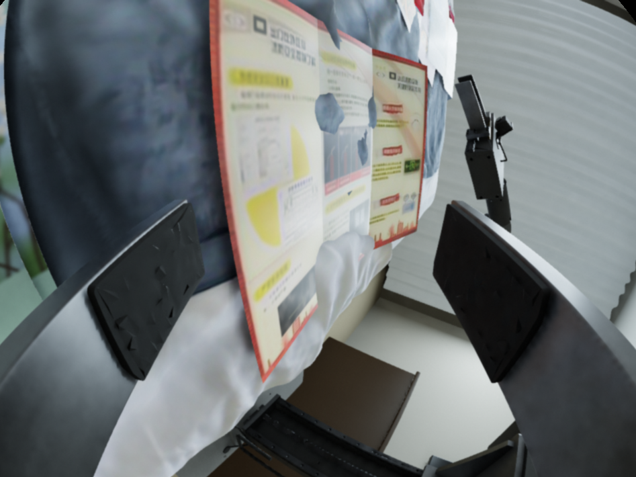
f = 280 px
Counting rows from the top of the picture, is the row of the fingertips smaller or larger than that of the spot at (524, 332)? Smaller.
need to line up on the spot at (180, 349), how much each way Left: 7.6 cm, then down: 7.9 cm.
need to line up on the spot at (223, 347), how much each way Left: 5.8 cm, then down: 9.3 cm.
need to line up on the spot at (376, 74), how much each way Right: 5.2 cm, then up: 7.8 cm.
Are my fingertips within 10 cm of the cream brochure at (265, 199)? Yes.
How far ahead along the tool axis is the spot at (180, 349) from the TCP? ~2.3 cm.
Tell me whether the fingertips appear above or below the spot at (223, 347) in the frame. Above.
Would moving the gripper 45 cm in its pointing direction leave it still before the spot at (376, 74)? No.
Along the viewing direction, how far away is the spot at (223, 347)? ~16.0 cm.
